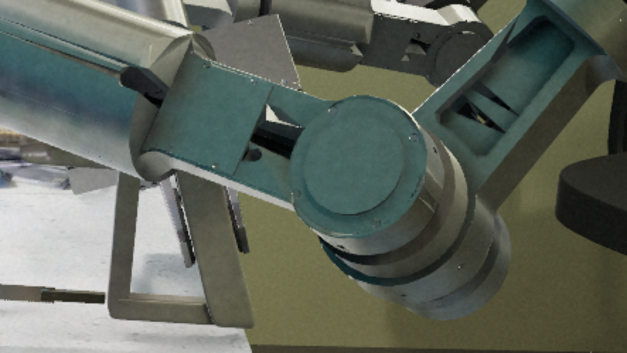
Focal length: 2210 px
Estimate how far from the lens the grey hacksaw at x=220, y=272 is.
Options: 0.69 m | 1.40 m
1.40 m
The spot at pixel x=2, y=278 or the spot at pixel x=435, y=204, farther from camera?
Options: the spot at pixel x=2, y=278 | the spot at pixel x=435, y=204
the spot at pixel x=2, y=278
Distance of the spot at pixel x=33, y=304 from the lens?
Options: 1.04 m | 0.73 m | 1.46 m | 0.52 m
1.46 m
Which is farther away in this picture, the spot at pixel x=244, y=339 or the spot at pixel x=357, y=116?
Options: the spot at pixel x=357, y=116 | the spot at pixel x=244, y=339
the spot at pixel x=244, y=339
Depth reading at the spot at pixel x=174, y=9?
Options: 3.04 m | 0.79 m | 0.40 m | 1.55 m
1.55 m
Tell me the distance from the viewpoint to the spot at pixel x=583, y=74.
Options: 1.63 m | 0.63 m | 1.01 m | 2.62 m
1.01 m
